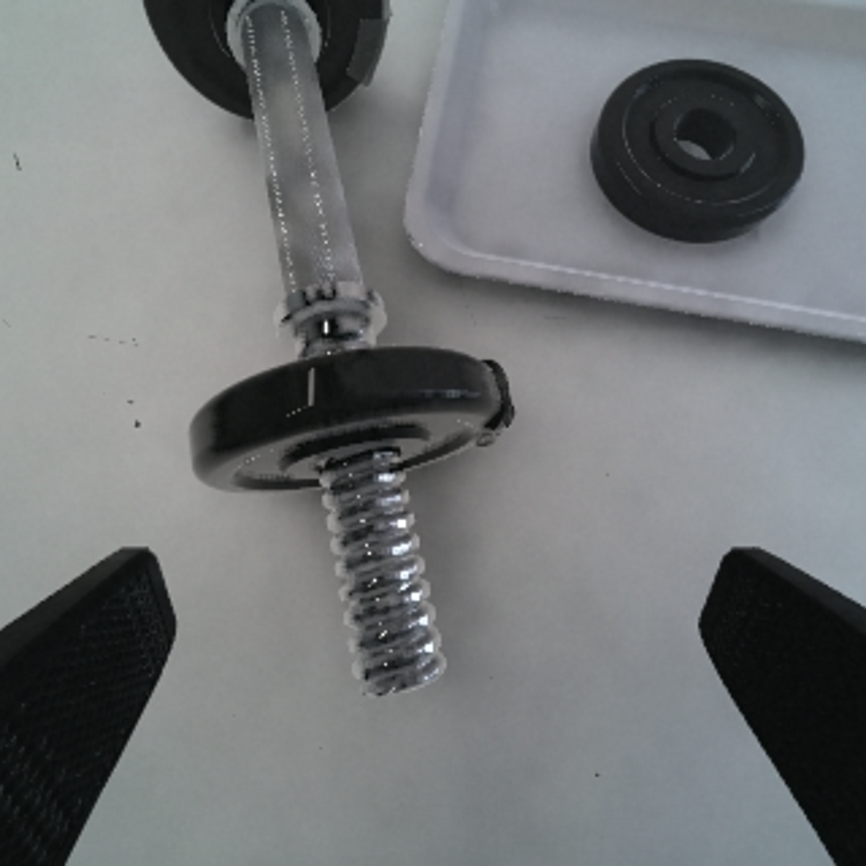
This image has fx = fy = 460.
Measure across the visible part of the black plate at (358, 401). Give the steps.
Real size ~ 9.5 cm
Edge pixels: (189, 449), (508, 381)
Apparent size = sqrt((508 - 189)**2 + (449 - 381)**2) = 326 px
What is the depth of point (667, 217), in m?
0.204
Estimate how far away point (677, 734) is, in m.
0.170
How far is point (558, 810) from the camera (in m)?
0.164
